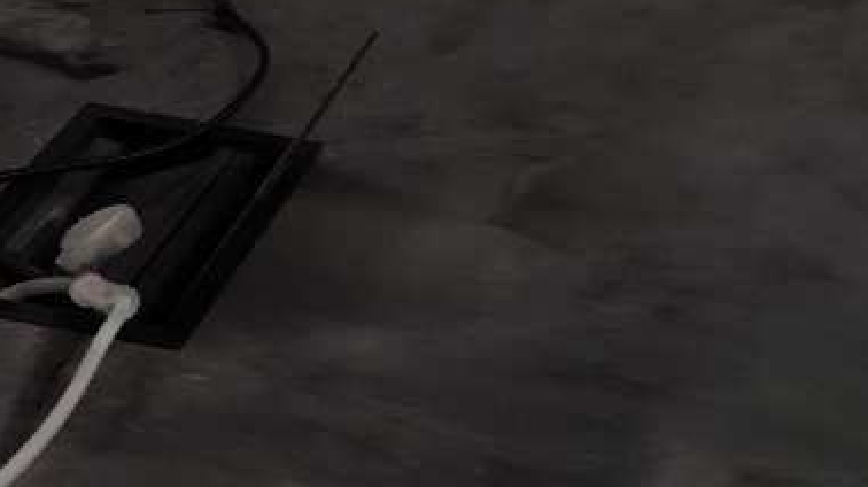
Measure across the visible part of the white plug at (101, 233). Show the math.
Physical size ≈ 4.1 cm
Opposite edges: (62, 251), (138, 218)
Size in the image = √((138 - 62)² + (251 - 218)²) = 83 px
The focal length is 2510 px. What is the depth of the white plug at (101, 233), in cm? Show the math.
Depth = focal length × physical size / size in the image = 2510 × 4.1 / 83 = 124.0 cm
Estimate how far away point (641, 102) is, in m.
1.476
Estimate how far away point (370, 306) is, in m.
1.225
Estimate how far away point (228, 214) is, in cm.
133.5
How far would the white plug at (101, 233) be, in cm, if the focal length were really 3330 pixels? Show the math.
Depth = focal length × physical size / size in the image = 3330 × 4.1 / 83 = 164.5 cm
